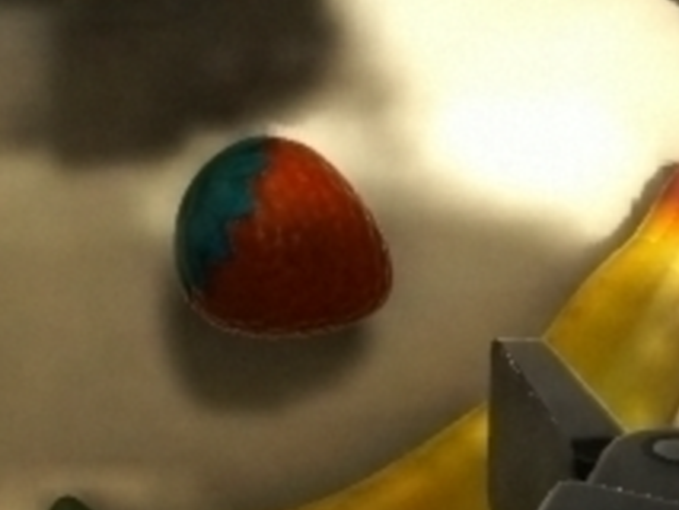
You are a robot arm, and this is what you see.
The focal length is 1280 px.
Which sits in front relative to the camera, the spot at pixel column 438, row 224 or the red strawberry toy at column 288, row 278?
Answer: red strawberry toy at column 288, row 278
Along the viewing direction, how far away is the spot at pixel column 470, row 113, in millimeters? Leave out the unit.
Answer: 303
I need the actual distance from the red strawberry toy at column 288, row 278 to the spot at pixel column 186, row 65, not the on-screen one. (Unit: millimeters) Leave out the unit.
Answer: 62
